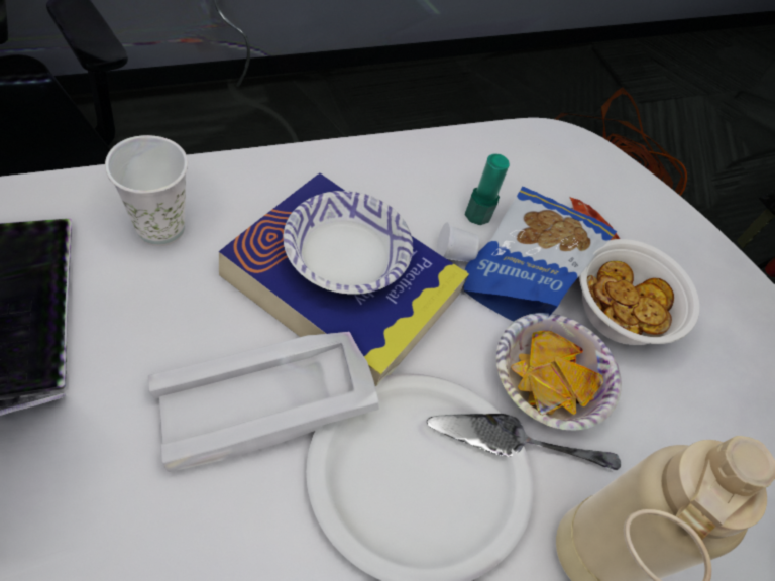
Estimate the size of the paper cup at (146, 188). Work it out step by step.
Physical span: about 13.1 cm
Opposite edges: (146, 135), (146, 243)
Span in pixels = 243 - 135 = 108 px
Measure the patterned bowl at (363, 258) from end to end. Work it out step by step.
Physical span: about 15.1 cm
Opposite edges: (283, 242), (412, 242)
Span in pixels = 412 - 283 = 129 px
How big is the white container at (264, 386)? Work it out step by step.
Physical span: about 22.3 cm
Opposite edges: (161, 423), (370, 371)
Span in pixels = sqrt((370 - 161)^2 + (423 - 371)^2) = 215 px
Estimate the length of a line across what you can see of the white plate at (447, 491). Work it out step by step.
Physical span: about 18.8 cm
Opposite edges: (337, 549), (473, 446)
Span in pixels = sqrt((473 - 337)^2 + (549 - 446)^2) = 171 px
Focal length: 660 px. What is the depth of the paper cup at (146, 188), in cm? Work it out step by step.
Distance from the camera = focal length * physical span / span in pixels = 660 * 13.1 / 108 = 80.1 cm
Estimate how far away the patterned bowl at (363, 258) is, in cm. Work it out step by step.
Distance from the camera = focal length * physical span / span in pixels = 660 * 15.1 / 129 = 77.3 cm
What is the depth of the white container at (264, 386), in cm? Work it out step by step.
Distance from the camera = focal length * physical span / span in pixels = 660 * 22.3 / 215 = 68.5 cm
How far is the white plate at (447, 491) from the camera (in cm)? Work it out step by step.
Distance from the camera = focal length * physical span / span in pixels = 660 * 18.8 / 171 = 72.6 cm
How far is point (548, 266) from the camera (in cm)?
82.9
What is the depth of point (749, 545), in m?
0.722
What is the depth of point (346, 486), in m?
0.688
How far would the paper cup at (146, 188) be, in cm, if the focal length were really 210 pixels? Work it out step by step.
Distance from the camera = focal length * physical span / span in pixels = 210 * 13.1 / 108 = 25.5 cm
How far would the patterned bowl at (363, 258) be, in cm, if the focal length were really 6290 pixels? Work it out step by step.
Distance from the camera = focal length * physical span / span in pixels = 6290 * 15.1 / 129 = 736.3 cm
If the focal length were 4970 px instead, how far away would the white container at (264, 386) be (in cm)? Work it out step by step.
Distance from the camera = focal length * physical span / span in pixels = 4970 * 22.3 / 215 = 515.5 cm
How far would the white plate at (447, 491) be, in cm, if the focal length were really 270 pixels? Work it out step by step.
Distance from the camera = focal length * physical span / span in pixels = 270 * 18.8 / 171 = 29.7 cm
